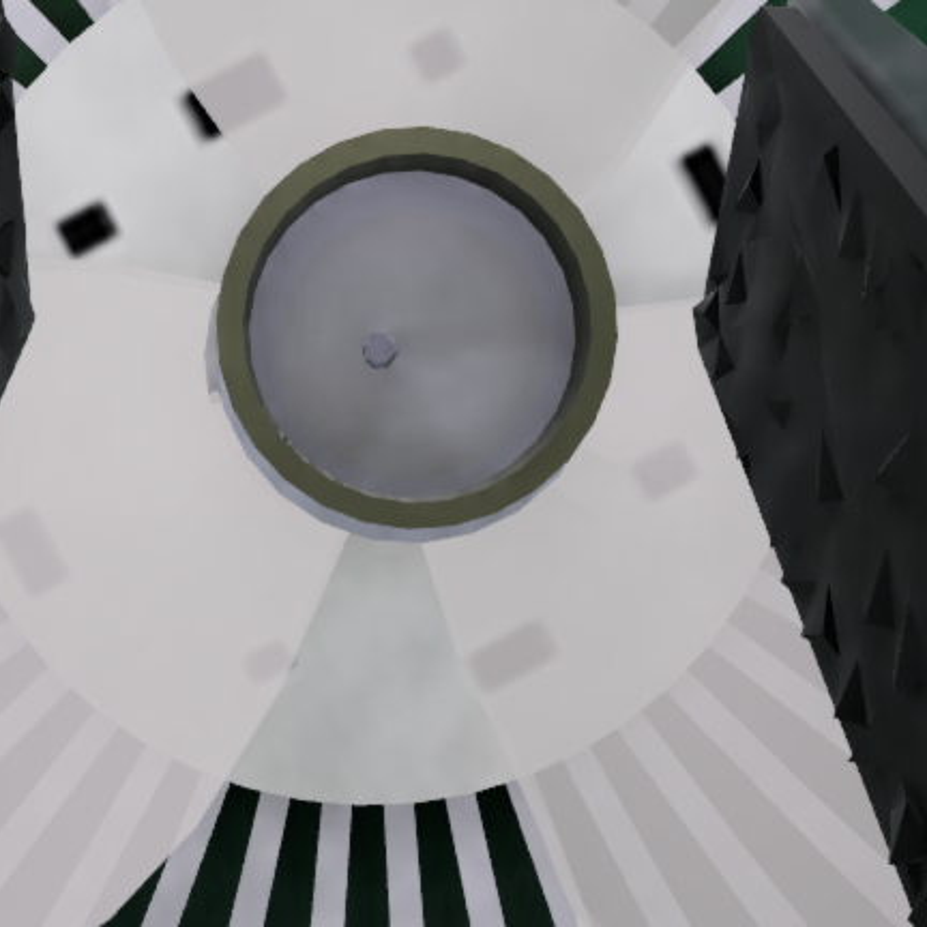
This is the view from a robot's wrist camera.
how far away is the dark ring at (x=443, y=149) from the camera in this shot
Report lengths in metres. 0.105 metres.
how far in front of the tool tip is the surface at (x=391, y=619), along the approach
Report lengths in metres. 0.032 metres.
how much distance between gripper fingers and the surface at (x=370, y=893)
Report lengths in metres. 0.092 metres.
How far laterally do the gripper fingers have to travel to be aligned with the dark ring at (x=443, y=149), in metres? Right 0.005 metres.
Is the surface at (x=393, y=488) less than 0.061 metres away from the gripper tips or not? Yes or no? Yes.
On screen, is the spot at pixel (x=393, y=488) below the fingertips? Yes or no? Yes.
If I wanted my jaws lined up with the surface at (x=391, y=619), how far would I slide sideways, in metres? Right 0.002 metres.
